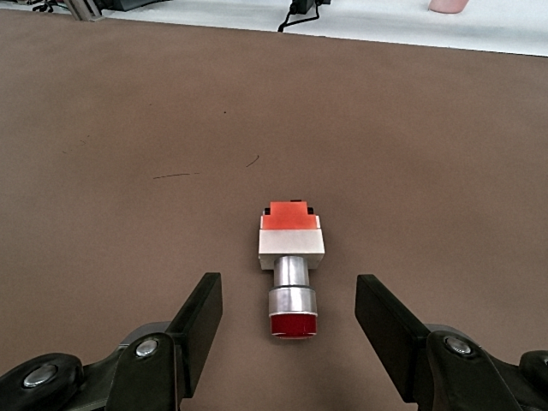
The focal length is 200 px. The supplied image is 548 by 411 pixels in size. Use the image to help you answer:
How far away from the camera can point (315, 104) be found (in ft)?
0.86

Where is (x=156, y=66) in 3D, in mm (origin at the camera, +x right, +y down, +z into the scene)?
(-192, -227, 332)

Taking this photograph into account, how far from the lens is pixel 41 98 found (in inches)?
10.85

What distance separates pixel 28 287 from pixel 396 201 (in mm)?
279

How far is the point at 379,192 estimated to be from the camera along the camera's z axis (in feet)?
0.60

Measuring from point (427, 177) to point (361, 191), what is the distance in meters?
0.07

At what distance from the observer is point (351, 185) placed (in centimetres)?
18.7

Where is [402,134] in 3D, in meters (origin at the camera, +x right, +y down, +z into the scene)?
(0.142, -0.079, 0.227)

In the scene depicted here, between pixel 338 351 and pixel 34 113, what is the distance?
0.41m

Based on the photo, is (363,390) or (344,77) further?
(344,77)

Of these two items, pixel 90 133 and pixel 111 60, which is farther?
pixel 111 60

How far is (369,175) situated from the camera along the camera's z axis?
19.3cm

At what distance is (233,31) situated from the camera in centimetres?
42.5

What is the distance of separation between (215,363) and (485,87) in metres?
0.45

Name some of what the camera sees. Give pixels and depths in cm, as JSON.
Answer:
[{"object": "red button switch", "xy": [279, 234], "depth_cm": 12.5}]

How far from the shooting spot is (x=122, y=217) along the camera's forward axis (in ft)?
0.55

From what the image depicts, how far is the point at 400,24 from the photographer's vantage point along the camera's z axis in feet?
1.49

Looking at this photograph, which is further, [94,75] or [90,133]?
[94,75]
